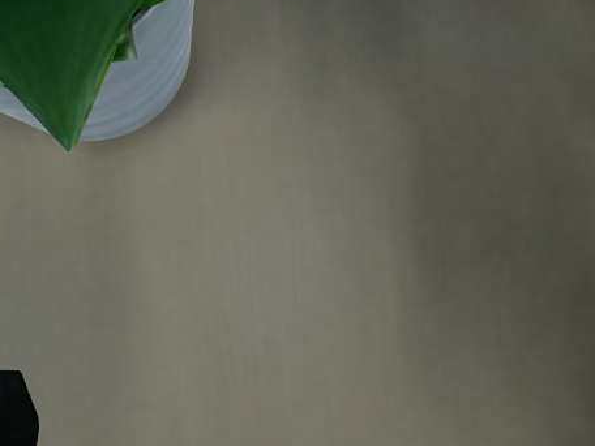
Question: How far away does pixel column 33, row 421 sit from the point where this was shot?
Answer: 4.2 inches

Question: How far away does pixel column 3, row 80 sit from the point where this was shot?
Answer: 5.1 inches

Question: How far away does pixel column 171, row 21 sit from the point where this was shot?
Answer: 8.3 inches

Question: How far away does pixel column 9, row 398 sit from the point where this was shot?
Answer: 3.9 inches

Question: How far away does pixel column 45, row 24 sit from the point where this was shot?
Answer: 5.5 inches

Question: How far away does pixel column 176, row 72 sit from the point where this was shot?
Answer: 10.2 inches

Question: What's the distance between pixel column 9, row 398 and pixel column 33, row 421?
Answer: 0.4 inches

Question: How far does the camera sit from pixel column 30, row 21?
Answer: 5.5 inches

